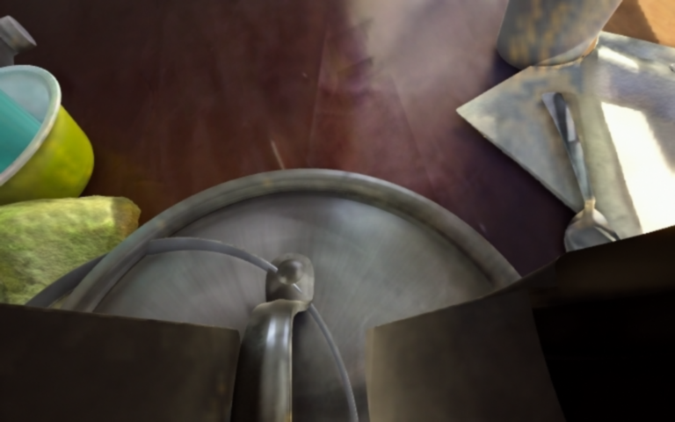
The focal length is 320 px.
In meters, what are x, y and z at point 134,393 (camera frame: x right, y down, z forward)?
(-0.025, 0.022, 0.039)

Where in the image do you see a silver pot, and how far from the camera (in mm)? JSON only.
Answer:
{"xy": [232, 251], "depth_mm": 130}

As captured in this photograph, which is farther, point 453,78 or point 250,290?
point 453,78

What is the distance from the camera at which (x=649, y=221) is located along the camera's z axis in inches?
7.59

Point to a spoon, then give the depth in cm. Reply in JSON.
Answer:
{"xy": [580, 223], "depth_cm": 19.8}

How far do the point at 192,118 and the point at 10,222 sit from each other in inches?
5.77

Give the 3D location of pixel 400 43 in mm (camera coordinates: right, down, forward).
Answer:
(58, -155, 296)

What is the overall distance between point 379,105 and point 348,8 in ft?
0.456

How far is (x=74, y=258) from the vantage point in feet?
0.621

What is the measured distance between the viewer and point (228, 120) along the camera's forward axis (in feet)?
0.908

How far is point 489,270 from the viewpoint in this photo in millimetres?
127

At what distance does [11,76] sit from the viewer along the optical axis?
0.244 metres

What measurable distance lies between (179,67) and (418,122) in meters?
0.240

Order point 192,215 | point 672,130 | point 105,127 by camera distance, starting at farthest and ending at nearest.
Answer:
point 105,127 → point 672,130 → point 192,215

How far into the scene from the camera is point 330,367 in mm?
106

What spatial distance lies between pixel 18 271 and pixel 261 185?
149 millimetres

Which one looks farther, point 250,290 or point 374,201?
point 374,201

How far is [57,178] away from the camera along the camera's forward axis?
22.7 centimetres

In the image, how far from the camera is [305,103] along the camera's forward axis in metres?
0.275
